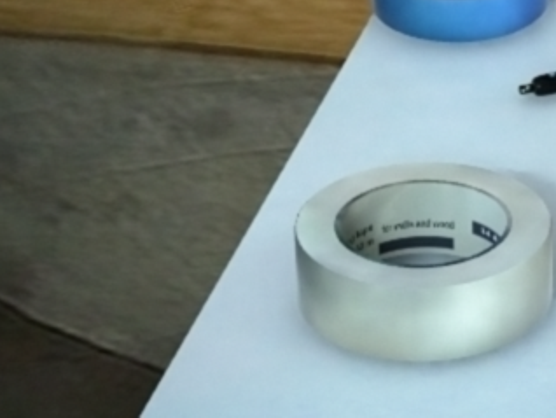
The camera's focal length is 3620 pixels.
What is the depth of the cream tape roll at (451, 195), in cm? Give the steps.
Physical span ≈ 11.5 cm
Edge pixels: (295, 262), (552, 262)
Span in pixels = 552 - 295 = 257 px
Distance = focal length · physical span / span in pixels = 3620 · 11.5 / 257 = 162.0 cm
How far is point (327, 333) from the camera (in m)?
1.61
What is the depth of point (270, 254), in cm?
168.7
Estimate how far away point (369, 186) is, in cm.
166.5
